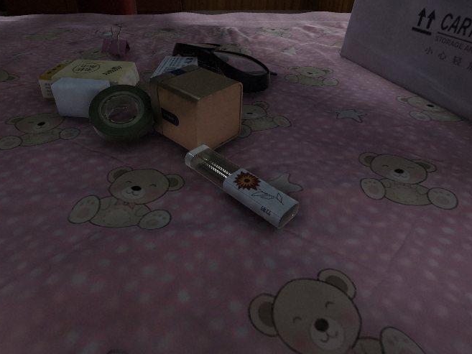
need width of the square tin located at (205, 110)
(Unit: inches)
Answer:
Approx. 2.4 inches
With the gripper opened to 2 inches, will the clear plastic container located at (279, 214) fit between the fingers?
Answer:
Yes
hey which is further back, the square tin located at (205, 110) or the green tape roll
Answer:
The green tape roll
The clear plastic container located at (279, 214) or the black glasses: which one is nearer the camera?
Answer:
The clear plastic container
